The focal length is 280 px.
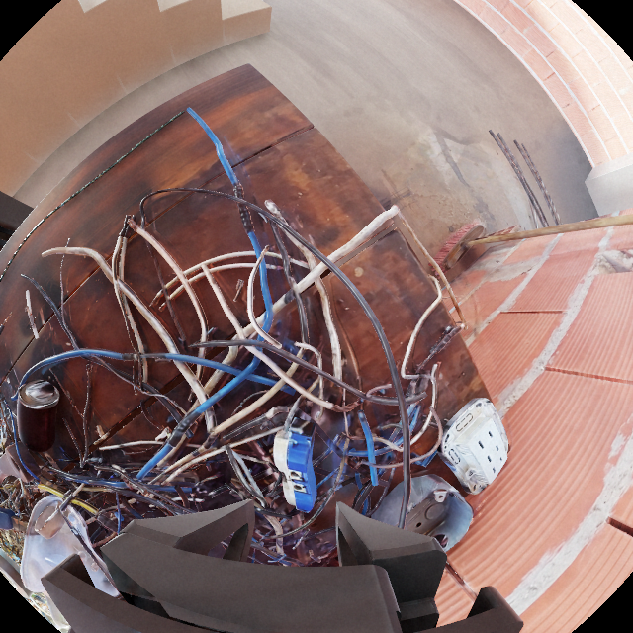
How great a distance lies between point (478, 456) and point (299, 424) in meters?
0.161

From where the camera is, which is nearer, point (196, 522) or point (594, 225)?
point (196, 522)

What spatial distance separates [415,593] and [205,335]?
0.606 ft

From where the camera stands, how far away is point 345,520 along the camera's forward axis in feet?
0.276

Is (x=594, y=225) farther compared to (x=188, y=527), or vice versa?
(x=594, y=225)

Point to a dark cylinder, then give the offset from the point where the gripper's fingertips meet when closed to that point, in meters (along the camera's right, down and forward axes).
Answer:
[37, 418], offset (-0.205, -0.019, 0.012)

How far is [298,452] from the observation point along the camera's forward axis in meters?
0.155

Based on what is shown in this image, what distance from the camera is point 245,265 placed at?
19.1cm

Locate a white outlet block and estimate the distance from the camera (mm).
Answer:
(484, 445), 193 mm

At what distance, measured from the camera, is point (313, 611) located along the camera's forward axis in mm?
32

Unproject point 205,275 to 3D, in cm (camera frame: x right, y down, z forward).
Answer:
(-7.9, -2.9, 18.8)

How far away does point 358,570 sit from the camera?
0.044 m

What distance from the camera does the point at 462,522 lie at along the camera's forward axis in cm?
19.4

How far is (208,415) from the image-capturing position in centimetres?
16.9

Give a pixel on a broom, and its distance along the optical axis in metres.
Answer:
[468,229], 1.024 metres

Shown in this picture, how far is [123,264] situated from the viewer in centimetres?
17.4

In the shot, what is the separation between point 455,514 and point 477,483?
0.040 m

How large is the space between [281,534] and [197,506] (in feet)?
0.243

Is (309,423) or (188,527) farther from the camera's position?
(309,423)

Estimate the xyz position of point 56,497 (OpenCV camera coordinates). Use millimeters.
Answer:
(-233, 163, 134)
